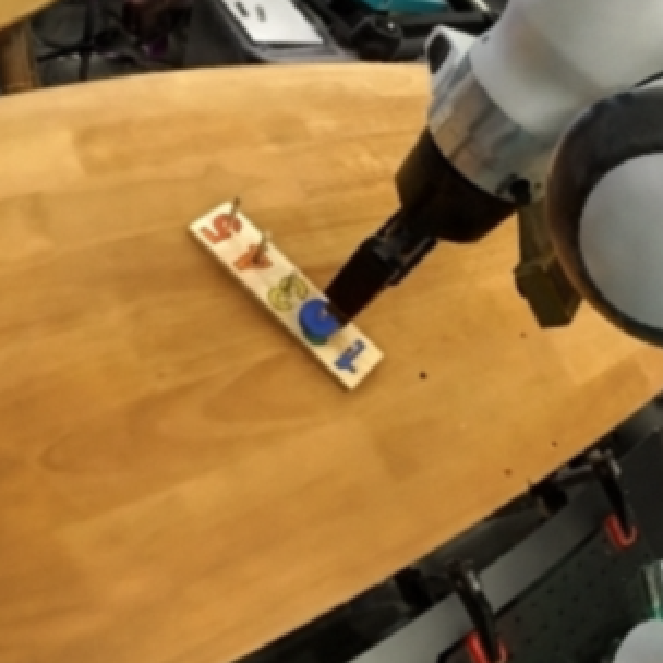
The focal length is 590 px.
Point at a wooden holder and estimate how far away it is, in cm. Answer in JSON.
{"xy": [260, 256], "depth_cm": 53.1}
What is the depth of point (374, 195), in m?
0.657
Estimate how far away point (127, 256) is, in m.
0.503
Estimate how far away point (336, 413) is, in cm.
52.4
